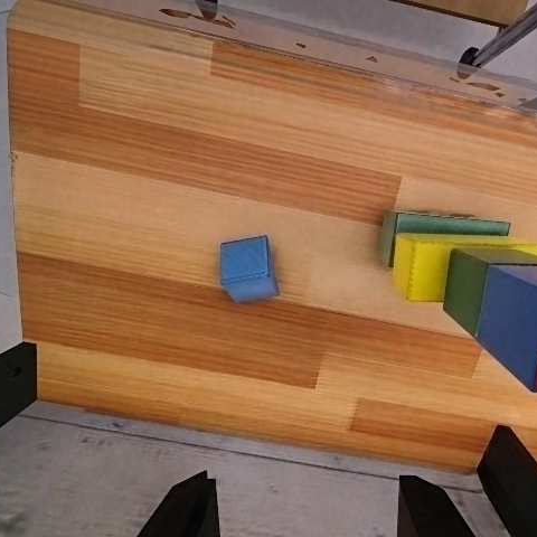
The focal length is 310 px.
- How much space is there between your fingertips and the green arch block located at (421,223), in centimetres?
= 13.0
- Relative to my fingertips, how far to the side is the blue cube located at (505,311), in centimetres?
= 6.0 to the right
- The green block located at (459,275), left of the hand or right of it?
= right
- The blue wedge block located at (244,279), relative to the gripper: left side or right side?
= left
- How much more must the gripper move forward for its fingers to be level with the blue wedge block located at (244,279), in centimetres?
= 9.9
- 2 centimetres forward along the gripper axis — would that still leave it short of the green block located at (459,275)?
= yes
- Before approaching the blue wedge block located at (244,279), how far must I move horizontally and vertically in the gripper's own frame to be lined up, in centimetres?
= 3.7 to the left / 4.2 up
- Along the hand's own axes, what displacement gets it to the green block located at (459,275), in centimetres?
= 6.1 to the right / 5.6 up / 5.0 forward
